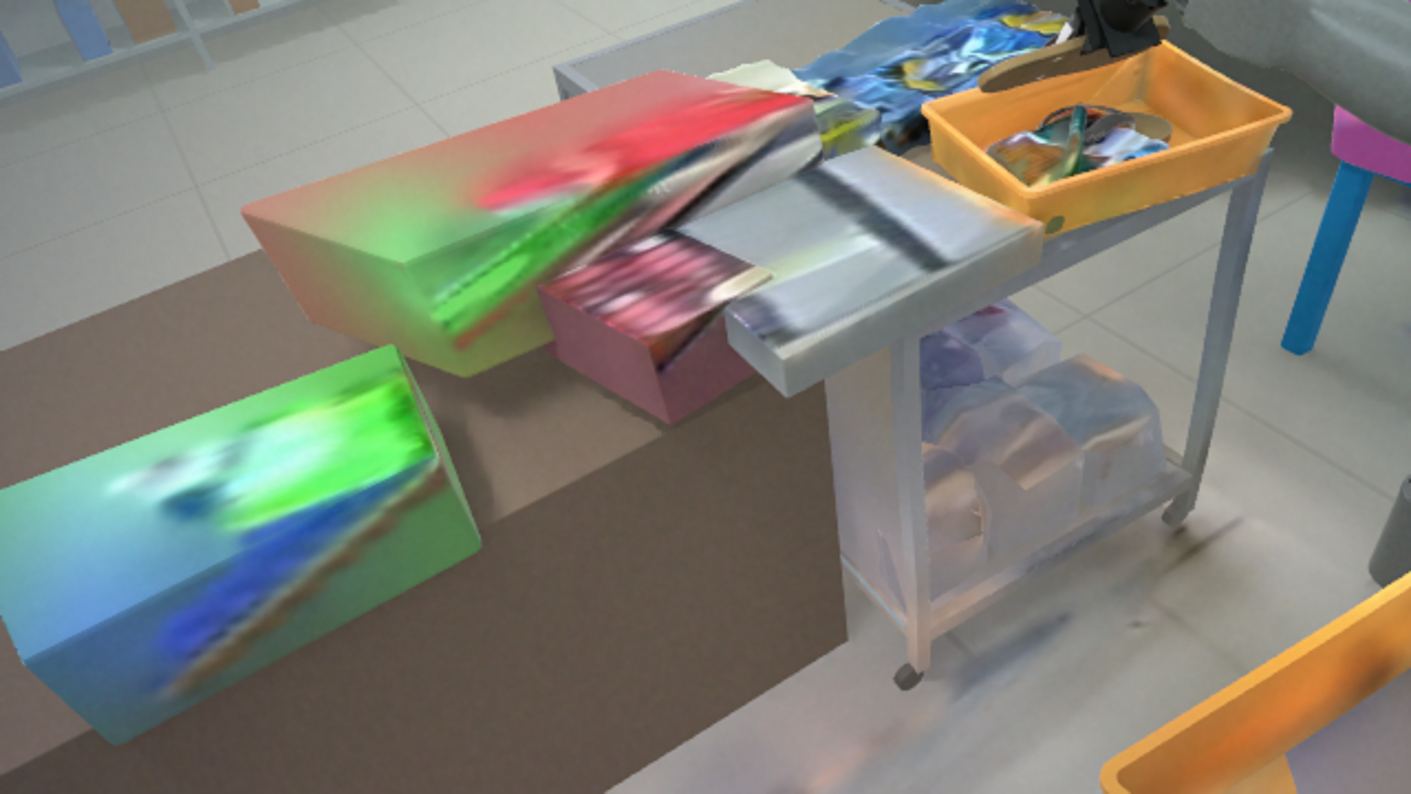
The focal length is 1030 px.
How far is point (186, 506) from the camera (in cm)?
107.8
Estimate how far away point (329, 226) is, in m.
1.20
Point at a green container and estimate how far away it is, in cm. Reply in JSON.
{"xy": [181, 543], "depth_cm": 103.7}
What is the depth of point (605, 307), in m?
1.18
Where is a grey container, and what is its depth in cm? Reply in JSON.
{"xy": [841, 248], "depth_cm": 121.9}
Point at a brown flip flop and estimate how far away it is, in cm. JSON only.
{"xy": [1043, 67], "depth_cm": 129.8}
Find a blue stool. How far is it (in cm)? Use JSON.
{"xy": [1348, 188], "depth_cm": 188.7}
